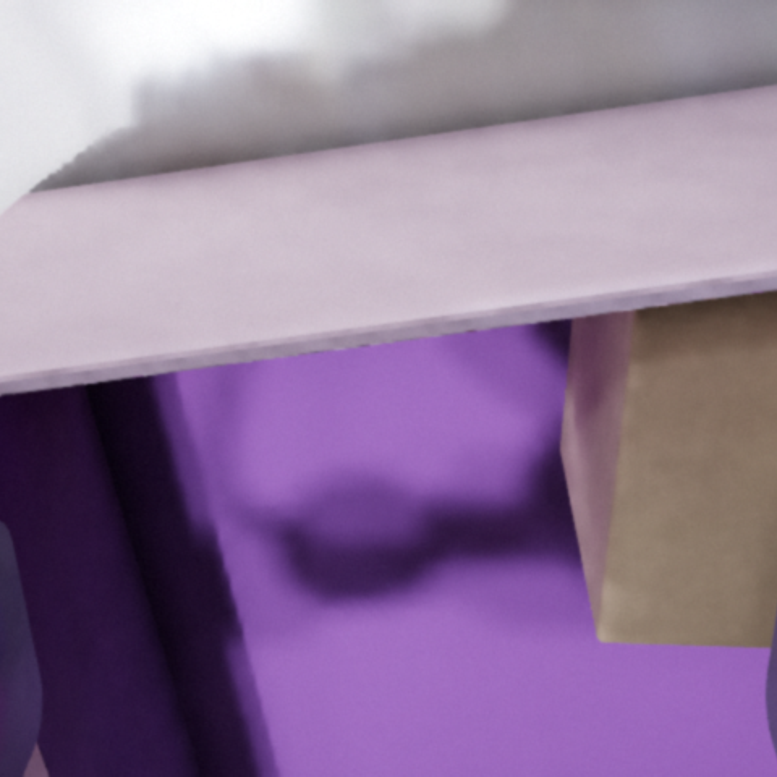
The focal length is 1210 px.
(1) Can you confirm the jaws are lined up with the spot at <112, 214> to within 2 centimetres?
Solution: no
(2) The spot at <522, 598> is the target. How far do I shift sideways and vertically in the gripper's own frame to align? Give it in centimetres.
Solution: To center the spot at <522, 598> on the tool axis, the gripper moves 1.6 centimetres right and 5.9 centimetres down.
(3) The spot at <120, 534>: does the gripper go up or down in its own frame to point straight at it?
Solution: Go down.
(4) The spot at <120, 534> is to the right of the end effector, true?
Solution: no
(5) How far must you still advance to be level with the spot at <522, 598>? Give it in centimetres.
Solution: Around 7.3 centimetres forward.
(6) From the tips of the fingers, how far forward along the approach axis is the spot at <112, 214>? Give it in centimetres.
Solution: That'd be 6.0 centimetres.
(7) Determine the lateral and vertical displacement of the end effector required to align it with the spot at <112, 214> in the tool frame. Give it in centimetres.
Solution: Move the gripper 3.8 centimetres left and 1.1 centimetres up.
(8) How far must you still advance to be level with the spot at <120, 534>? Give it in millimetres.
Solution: I'd say 70 millimetres.
